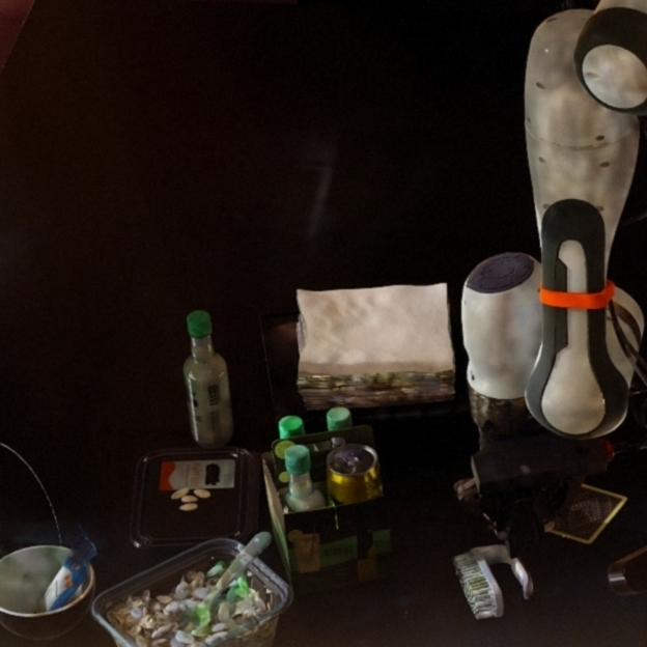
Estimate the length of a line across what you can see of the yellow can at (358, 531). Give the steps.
Actual span ≈ 15.1 cm
Endpoints: (350, 444), (364, 581)
Span in pixels = √((364 - 350)² + (581 - 444)²) = 138 px
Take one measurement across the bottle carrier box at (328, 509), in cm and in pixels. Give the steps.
Actual span ≈ 17.2 cm
Endpoints: (316, 433), (341, 587)
Span in pixels = √((341 - 316)² + (587 - 433)²) = 156 px
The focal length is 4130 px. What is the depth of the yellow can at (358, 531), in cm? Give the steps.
Distance from the camera = focal length · actual span / span in pixels = 4130 · 15.1 / 138 = 451.9 cm
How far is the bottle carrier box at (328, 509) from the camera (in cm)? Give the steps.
Distance from the camera = focal length · actual span / span in pixels = 4130 · 17.2 / 156 = 455.4 cm
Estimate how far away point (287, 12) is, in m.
5.289
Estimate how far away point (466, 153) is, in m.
5.005
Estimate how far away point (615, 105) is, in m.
3.799
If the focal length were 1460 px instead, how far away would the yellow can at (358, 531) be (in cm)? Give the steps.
Distance from the camera = focal length · actual span / span in pixels = 1460 · 15.1 / 138 = 159.8 cm
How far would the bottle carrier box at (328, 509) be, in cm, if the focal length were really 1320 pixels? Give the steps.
Distance from the camera = focal length · actual span / span in pixels = 1320 · 17.2 / 156 = 145.5 cm
